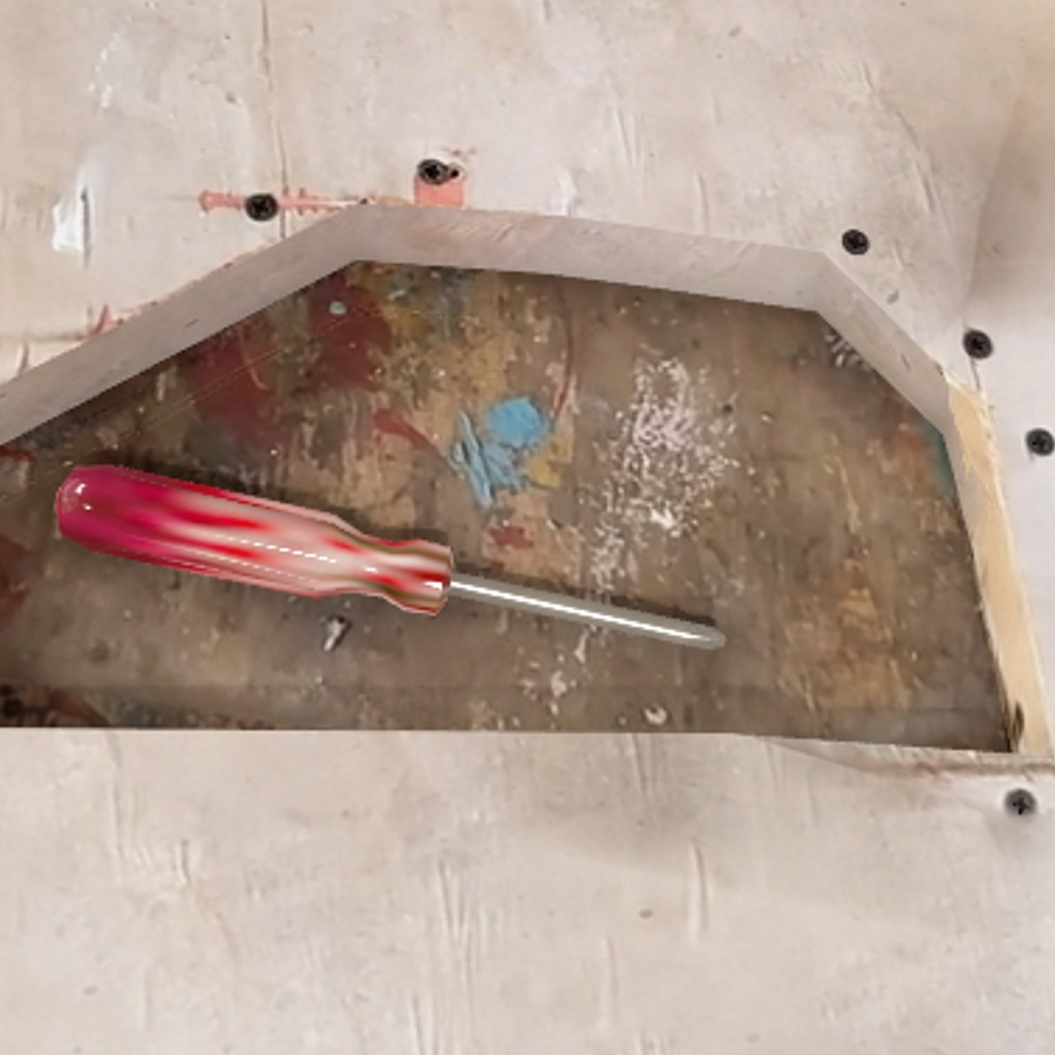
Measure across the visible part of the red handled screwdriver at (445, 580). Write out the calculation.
Actual size: about 16.9 cm
Endpoints: (56, 499), (724, 638)
Size in the image = sqrt((724 - 56)^2 + (638 - 499)^2) = 682 px
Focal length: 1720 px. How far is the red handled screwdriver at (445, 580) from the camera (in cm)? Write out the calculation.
Distance from the camera = focal length * actual size / size in the image = 1720 * 16.9 / 682 = 42.6 cm
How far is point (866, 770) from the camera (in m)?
0.41
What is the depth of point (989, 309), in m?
0.47
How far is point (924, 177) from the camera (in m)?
0.48
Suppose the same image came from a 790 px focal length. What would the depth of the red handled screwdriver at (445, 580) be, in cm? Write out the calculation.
Distance from the camera = focal length * actual size / size in the image = 790 * 16.9 / 682 = 19.6 cm
